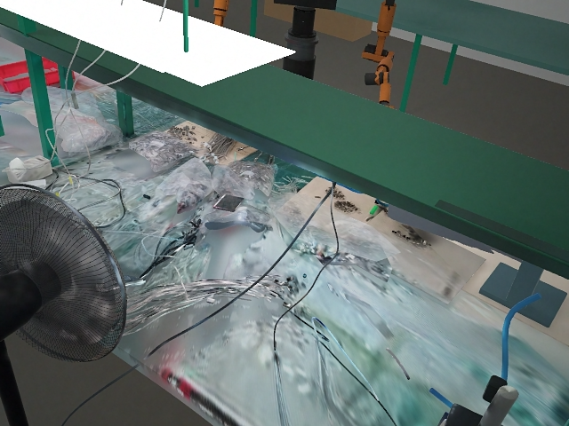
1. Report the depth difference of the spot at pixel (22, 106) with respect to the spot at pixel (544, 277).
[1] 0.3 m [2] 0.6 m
2
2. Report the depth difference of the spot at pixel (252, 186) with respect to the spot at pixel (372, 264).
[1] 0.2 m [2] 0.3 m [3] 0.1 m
2
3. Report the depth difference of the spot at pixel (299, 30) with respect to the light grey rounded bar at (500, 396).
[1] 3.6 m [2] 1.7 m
2
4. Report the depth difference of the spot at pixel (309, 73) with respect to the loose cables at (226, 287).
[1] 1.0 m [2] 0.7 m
1
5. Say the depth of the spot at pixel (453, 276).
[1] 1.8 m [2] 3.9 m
1
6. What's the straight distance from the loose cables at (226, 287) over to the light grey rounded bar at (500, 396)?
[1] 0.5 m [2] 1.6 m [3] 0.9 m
3
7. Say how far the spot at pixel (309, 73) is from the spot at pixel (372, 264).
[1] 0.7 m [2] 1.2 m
2
